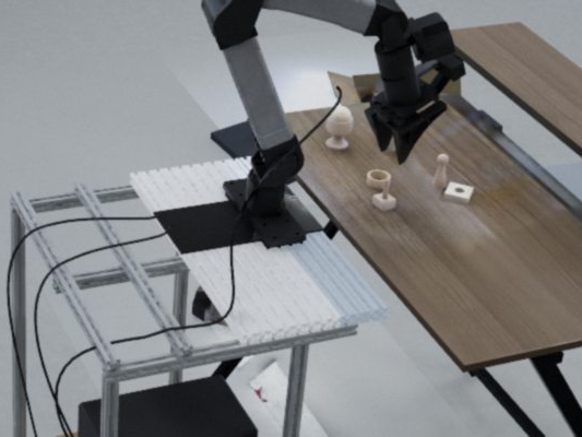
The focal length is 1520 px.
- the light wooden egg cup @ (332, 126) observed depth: 2.71 metres
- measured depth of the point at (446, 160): 2.62 metres
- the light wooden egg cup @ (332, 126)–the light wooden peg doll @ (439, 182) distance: 0.22 metres
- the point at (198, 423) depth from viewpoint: 2.43 metres
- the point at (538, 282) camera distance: 2.41 metres
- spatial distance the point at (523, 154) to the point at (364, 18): 0.58 metres
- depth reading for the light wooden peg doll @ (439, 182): 2.64 metres
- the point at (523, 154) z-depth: 2.79 metres
